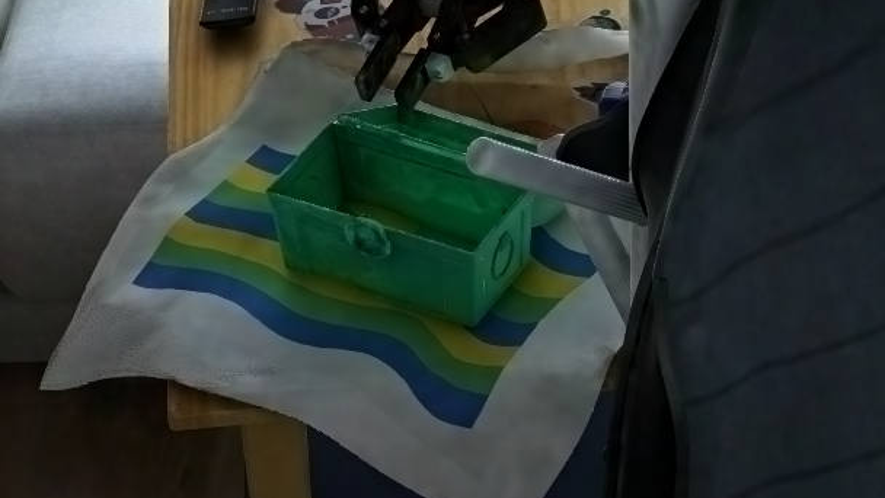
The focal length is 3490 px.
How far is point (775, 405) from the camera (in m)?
1.517
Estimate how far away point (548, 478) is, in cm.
194.9
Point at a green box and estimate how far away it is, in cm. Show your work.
Location: (306, 207)
Opposite edges: (287, 168), (529, 243)
Size in pixels = sqrt((529 - 287)**2 + (243 - 168)**2) = 253 px
Actual size ~ 15.0 cm
Depth = focal length * actual size / size in pixels = 3490 * 15.0 / 253 = 206.9 cm
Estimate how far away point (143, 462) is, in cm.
340.1
